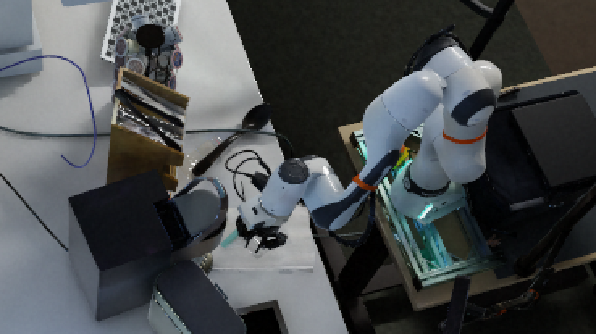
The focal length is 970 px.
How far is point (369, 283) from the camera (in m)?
3.412
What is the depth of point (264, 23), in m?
4.023
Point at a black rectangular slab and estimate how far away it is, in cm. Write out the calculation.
Position in the image: (577, 142)
Opposite edges: (545, 101), (586, 180)
Span in pixels = sqrt((586 - 545)**2 + (180 - 101)**2) = 89 px
Physical span ~ 26.1 cm
Depth = focal length * physical span / span in pixels = 970 * 26.1 / 89 = 284.5 cm
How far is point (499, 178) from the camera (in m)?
2.682
